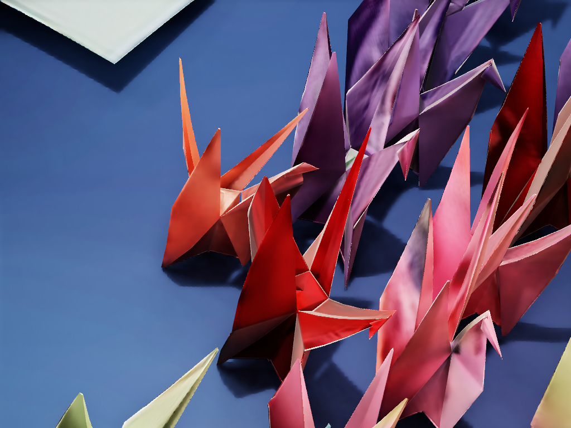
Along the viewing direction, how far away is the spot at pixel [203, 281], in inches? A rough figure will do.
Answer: 24
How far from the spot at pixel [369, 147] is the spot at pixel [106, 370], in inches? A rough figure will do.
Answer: 4
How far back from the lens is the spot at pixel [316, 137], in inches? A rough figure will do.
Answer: 23
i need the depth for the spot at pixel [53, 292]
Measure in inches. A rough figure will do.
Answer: 24
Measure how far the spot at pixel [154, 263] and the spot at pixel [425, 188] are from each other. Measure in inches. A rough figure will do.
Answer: 4
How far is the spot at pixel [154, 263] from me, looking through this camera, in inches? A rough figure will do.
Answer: 24
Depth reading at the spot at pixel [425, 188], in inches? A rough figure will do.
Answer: 26
